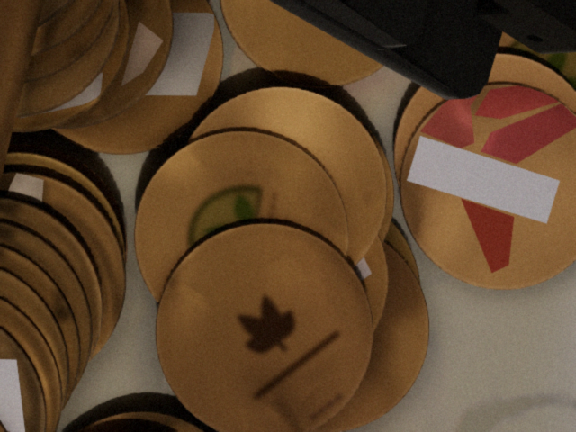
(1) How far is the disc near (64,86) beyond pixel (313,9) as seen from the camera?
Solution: Something like 17.8 cm.
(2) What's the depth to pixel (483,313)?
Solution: 40.8 cm from the camera.
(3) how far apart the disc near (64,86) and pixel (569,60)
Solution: Somewhere around 13.8 cm.
